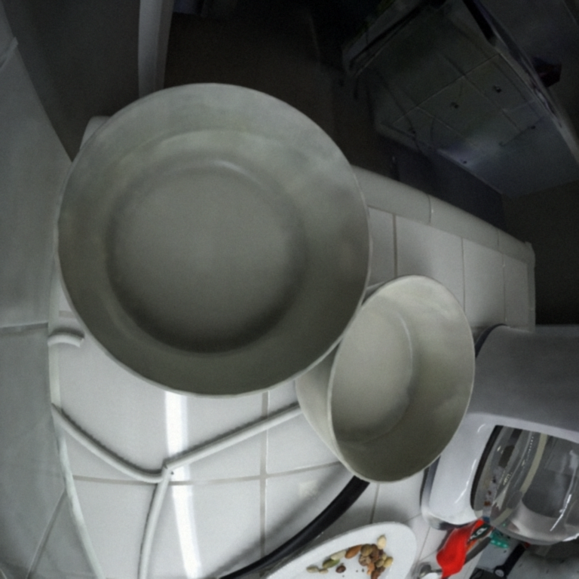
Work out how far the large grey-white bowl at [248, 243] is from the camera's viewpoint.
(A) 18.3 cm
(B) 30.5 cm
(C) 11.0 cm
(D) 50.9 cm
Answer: A
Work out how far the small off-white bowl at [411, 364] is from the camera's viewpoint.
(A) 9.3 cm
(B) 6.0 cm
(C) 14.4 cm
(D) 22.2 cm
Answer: D
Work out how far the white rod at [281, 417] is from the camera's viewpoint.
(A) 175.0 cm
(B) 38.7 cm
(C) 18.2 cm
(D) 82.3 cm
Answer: C
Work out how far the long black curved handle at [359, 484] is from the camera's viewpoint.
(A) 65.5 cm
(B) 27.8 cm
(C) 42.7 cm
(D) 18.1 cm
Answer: D
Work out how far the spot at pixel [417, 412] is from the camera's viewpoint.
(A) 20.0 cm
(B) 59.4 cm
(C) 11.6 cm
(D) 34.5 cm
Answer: A
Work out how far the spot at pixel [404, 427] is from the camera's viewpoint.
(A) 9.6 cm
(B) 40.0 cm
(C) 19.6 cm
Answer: C
